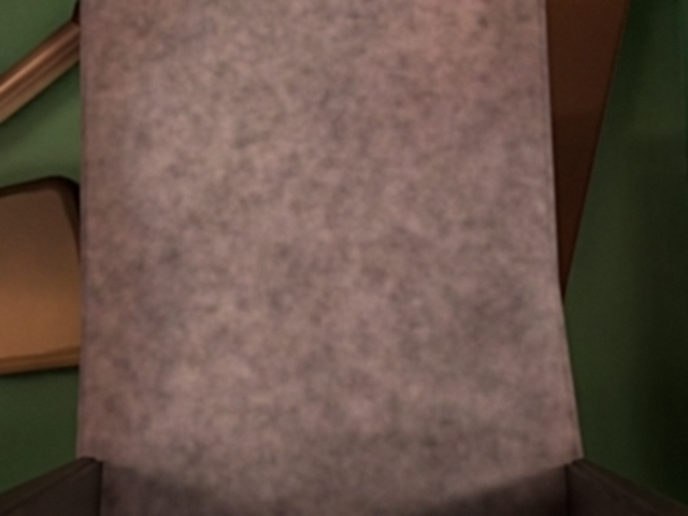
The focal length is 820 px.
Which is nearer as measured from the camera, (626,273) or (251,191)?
(251,191)

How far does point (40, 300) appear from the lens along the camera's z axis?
0.751 ft

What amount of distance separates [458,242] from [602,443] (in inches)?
6.03

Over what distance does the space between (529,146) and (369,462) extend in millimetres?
50

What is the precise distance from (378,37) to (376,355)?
1.88 inches

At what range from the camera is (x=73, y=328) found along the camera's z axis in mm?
228

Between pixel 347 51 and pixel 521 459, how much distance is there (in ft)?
0.210

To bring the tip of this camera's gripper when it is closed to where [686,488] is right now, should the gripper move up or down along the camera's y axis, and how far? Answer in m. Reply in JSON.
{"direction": "down", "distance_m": 0.037}

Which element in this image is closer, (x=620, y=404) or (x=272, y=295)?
(x=272, y=295)

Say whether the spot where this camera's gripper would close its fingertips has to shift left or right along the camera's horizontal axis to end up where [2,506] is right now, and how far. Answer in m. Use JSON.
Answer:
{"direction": "left", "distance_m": 0.033}

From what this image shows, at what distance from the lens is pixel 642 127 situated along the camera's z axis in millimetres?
252

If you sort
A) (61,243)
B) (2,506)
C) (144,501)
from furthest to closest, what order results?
(61,243)
(144,501)
(2,506)

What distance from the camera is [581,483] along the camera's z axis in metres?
0.102

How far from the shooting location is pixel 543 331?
4.48 inches

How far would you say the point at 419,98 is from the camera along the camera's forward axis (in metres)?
0.122

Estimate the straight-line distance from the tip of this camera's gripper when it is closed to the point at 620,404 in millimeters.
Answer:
149

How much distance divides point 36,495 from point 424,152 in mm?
68

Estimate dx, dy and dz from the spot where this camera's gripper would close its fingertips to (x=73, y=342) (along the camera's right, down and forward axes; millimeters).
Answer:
(-72, -8, 104)

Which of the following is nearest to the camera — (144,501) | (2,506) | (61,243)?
(2,506)

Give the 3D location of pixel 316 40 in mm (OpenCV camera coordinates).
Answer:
(-4, -33, 124)

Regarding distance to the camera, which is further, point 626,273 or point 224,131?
point 626,273

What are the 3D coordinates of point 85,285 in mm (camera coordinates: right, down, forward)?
(-37, 4, 118)

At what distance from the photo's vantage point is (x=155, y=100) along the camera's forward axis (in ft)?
0.404

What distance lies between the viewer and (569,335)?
0.248 meters

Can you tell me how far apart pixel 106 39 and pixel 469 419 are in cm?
7.8

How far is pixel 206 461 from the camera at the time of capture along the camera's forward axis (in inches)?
4.39

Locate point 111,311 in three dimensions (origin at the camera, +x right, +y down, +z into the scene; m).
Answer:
(-0.033, 0.008, 0.116)
